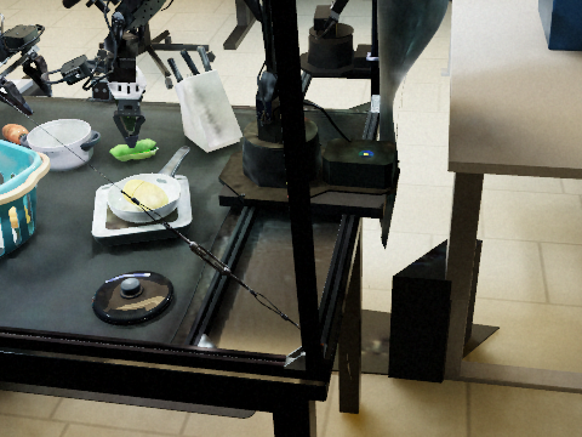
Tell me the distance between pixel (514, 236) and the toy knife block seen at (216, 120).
From pixel (514, 236) to the toy knife block seen at (216, 120) it is 1.38 m.
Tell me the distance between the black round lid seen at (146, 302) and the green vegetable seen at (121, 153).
From the black round lid seen at (146, 302) to the green vegetable seen at (121, 153) it is 0.44 m.
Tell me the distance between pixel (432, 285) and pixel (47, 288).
From pixel (432, 285) to pixel (47, 288) it is 0.95 m.
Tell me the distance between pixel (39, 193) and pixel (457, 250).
From pixel (39, 193) to pixel (457, 250) it is 0.90 m.
